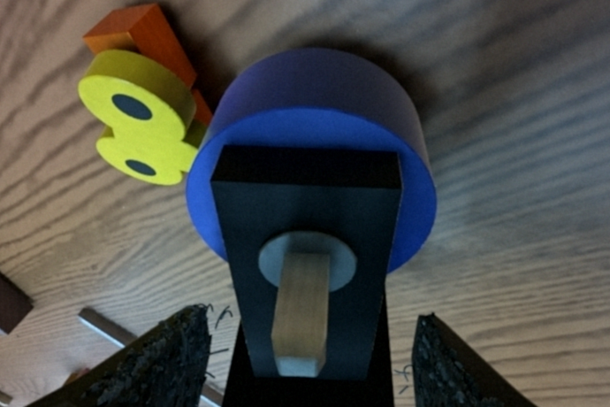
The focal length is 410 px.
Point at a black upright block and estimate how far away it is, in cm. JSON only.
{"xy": [272, 150], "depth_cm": 6.9}
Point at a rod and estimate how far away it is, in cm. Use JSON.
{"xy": [110, 330], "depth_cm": 25.9}
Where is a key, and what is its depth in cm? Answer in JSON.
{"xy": [156, 112], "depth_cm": 9.3}
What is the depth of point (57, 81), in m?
0.130
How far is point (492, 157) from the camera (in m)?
0.104
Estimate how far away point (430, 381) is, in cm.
7.9
